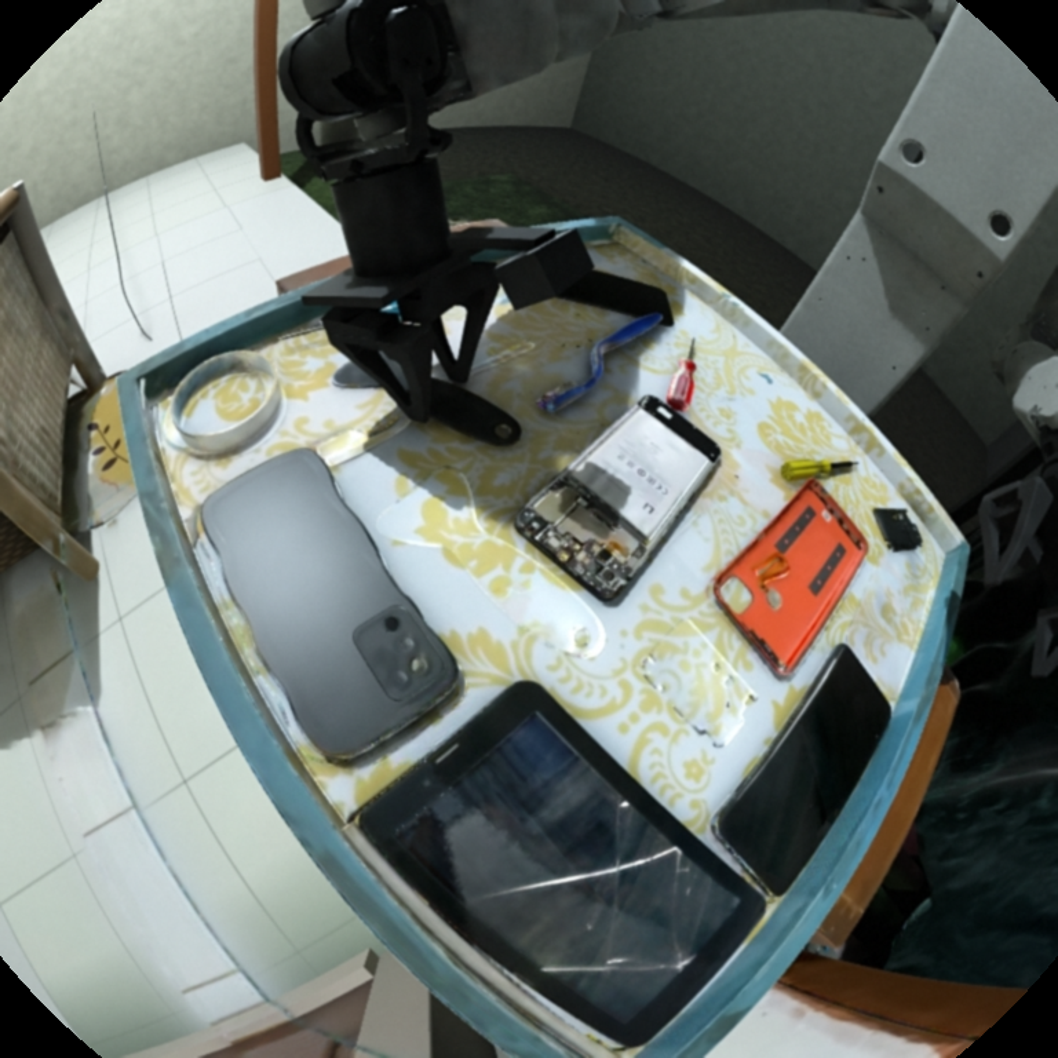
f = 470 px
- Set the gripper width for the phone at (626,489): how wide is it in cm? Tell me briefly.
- Best guess: 7.4 cm.
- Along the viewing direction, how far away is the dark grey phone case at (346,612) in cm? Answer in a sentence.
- I'd estimate 21.5 cm.
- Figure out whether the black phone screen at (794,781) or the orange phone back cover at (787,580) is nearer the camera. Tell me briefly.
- the black phone screen
